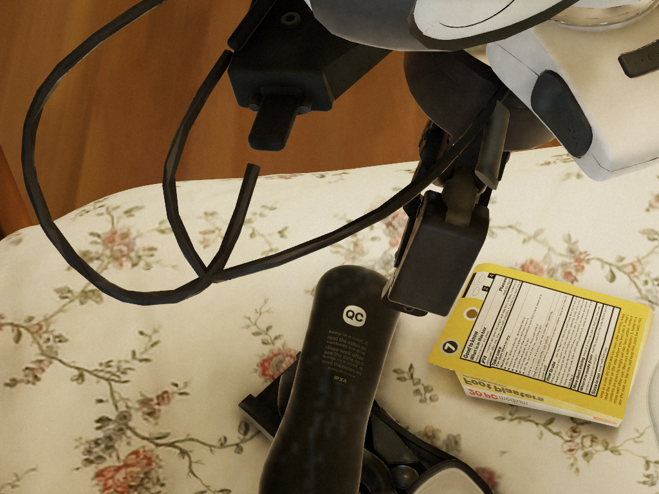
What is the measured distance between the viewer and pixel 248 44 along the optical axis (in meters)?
0.597

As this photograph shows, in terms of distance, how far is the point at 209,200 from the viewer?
105.0 centimetres

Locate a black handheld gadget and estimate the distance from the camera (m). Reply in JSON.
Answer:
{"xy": [356, 334], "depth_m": 0.916}

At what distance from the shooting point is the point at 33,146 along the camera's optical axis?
1.950 feet

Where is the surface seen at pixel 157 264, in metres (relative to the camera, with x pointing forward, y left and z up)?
(1.010, 0.106, -0.011)

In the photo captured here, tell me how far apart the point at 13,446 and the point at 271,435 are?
0.153 meters

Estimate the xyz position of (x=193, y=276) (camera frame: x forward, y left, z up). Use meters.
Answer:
(1.000, 0.083, -0.018)

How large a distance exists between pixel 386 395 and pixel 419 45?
0.458 metres

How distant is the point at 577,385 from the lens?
2.945 ft

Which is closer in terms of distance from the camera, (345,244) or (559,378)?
(559,378)

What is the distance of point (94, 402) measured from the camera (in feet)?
3.125

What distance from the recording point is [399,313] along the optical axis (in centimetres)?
94.7

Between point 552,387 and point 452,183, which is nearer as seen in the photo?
point 452,183

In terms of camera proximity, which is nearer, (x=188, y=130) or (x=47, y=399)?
(x=188, y=130)

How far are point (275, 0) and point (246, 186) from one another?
0.075m

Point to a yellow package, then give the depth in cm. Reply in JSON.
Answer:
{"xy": [598, 341], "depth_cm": 91.8}

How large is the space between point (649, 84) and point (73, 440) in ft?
1.556

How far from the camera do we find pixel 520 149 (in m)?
0.657

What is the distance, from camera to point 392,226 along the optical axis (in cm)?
100.7
